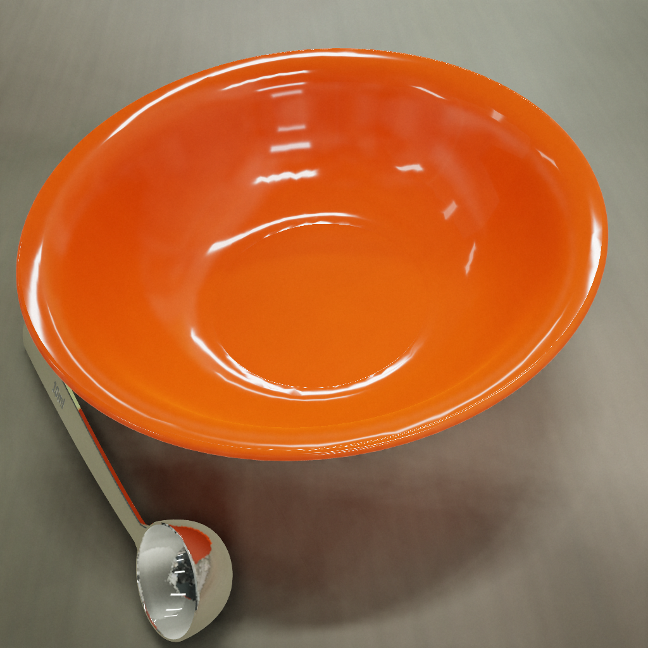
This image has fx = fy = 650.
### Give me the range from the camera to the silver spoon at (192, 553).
About 161 mm

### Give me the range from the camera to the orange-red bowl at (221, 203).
About 254 mm

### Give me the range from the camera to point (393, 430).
About 146 mm

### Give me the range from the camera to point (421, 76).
About 237 mm

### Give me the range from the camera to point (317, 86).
About 249 mm

